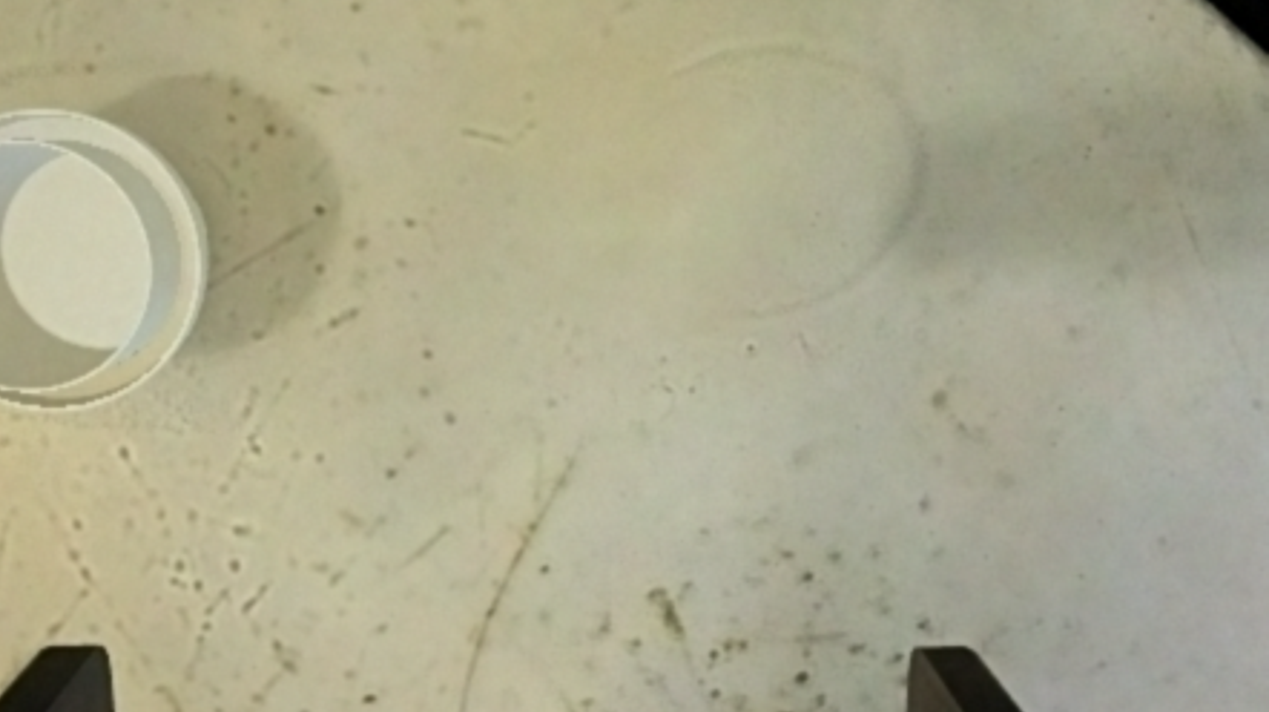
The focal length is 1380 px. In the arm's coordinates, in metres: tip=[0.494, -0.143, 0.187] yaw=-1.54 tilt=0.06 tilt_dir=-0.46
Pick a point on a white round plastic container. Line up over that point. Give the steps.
White round plastic container: pixel (38, 213)
Where the gripper would land: (501, 379)
Gap right in the image ≈ -0.125 m
Gap up in the image ≈ 0.047 m
Image right, in the arm's axes = (cos(yaw), sin(yaw)) = (cos(-1.54), sin(-1.54)) = (0.031, -1.000)
Image up, in the arm's axes = (-sin(yaw), cos(yaw)) = (1.000, 0.031)
Move = gap right × image right + gap up × image up = -0.125 × (0.031, -1.000) + 0.047 × (1.000, 0.031) = (0.043, 0.126) m
New position = tip + move = (0.494, -0.143) + (0.043, 0.126) = (0.537, -0.017) m
Distance to move = √(0.043² + 0.126²) = 0.133 m
Lined up already (within 0.02 m)? 0.133 ≥ 0.02, so no
